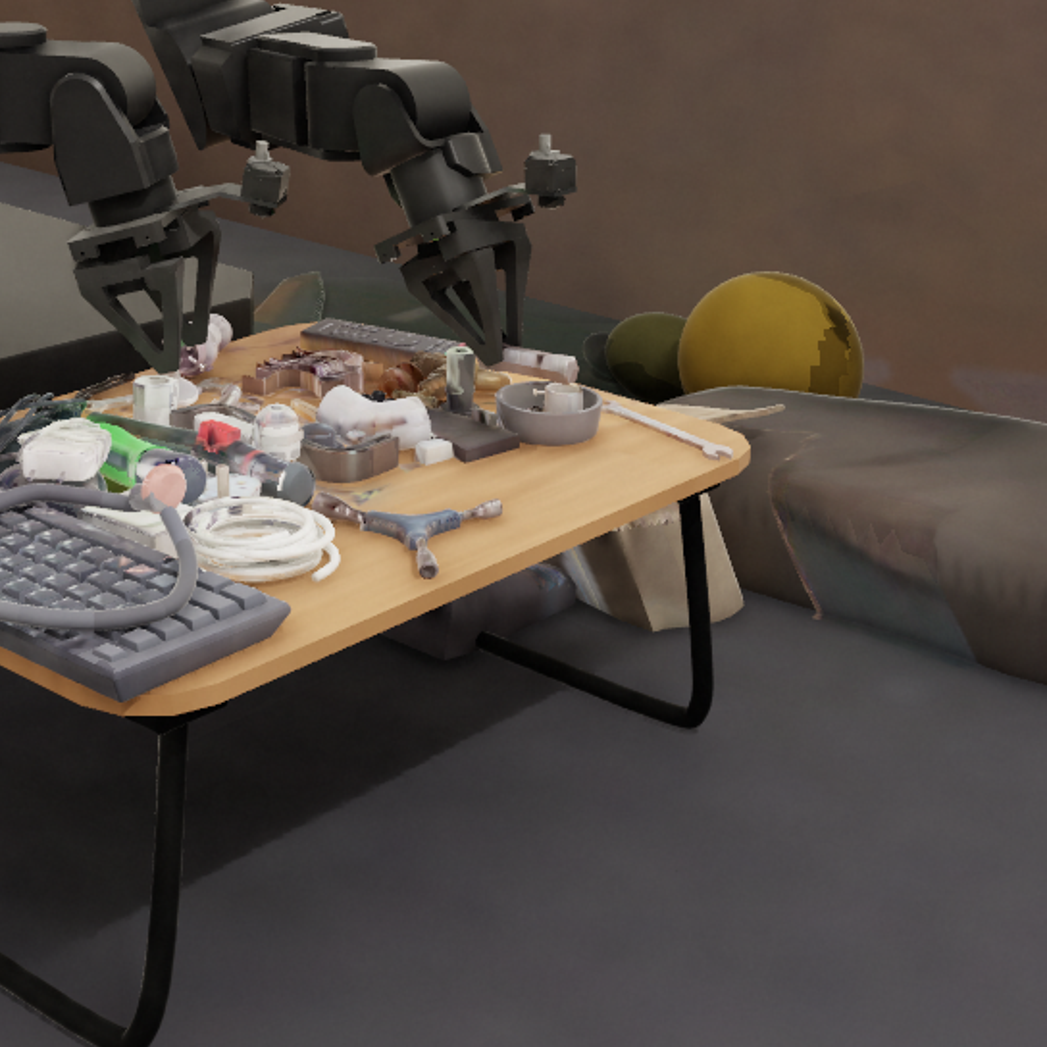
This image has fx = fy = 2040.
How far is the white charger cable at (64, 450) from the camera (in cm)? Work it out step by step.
Physical size ≈ 5.8 cm
Endpoints: (15, 458), (111, 444)
Size in the image = √((111 - 15)² + (458 - 444)²) = 97 px
Depth = focal length × physical size / size in the image = 2040 × 5.8 / 97 = 122.0 cm
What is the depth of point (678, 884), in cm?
133.3
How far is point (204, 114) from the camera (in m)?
1.588
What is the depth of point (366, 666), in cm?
162.3
